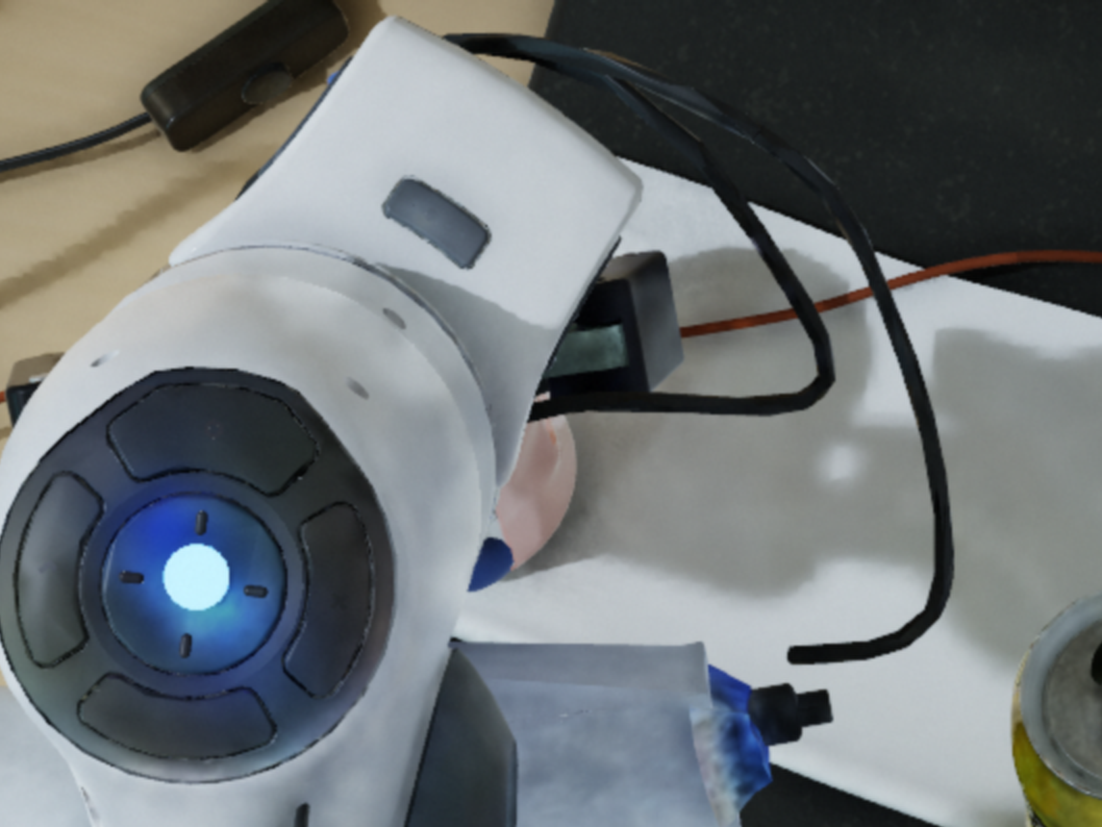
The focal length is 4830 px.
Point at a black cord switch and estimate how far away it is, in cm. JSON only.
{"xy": [315, 32], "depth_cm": 132.3}
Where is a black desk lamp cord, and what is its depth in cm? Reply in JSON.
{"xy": [73, 146], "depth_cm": 132.7}
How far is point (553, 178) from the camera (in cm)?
95.9
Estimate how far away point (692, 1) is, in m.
1.31
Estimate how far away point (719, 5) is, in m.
1.31
